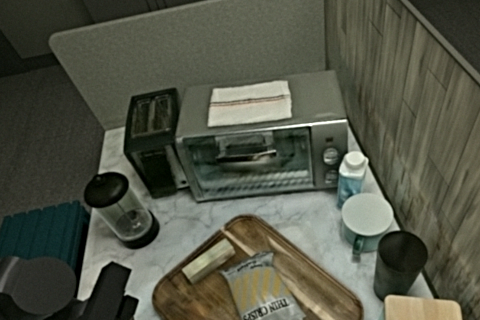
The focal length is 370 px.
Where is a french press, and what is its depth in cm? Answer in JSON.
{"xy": [113, 191], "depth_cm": 78.5}
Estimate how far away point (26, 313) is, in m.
0.340
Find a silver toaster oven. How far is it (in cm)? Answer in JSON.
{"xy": [216, 170], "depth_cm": 88.7}
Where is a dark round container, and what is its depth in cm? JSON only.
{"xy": [409, 249], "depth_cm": 71.4}
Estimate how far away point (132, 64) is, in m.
1.069
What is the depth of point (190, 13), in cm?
100.4
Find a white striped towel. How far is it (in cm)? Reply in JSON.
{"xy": [269, 98], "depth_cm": 87.9}
